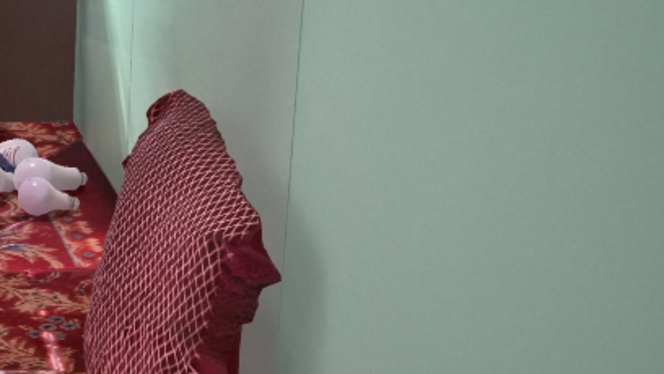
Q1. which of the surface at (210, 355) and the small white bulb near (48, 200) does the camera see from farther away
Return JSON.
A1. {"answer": "small white bulb near (48, 200)"}

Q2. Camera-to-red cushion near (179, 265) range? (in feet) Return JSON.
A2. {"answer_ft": 7.3}

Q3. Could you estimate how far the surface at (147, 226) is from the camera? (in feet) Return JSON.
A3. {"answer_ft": 7.7}

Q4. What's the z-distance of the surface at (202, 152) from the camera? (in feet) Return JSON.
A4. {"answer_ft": 7.6}

